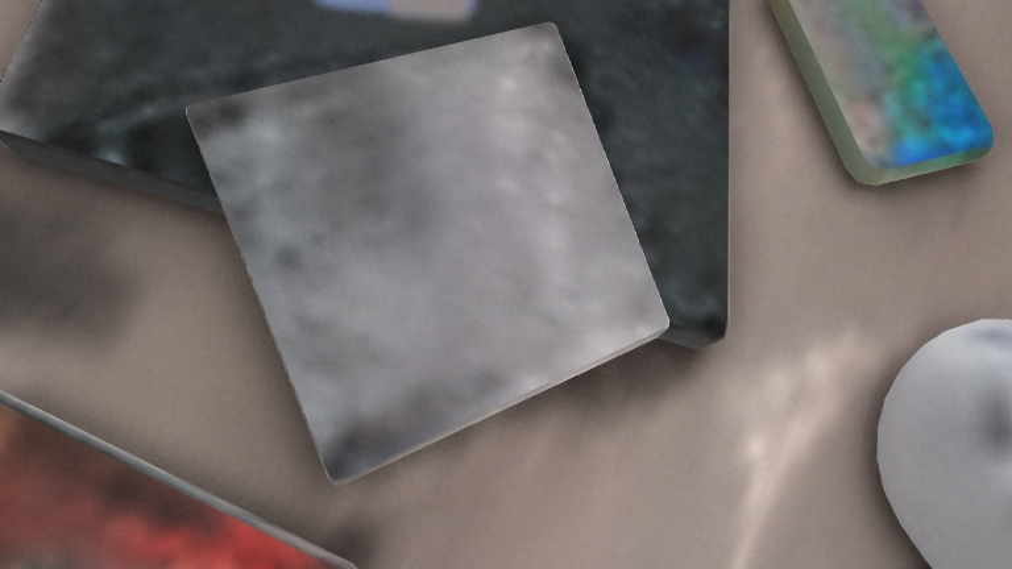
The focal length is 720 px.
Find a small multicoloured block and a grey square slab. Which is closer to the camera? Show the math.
Small multicoloured block: at (841, 48), depth ≈ 21.6 cm
Grey square slab: at (431, 264), depth ≈ 16.4 cm
Compare the depths: 16.4 < 21.6
Closer to the camera: grey square slab
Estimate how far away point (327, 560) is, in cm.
14.1
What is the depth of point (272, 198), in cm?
16.5
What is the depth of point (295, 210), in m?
0.165
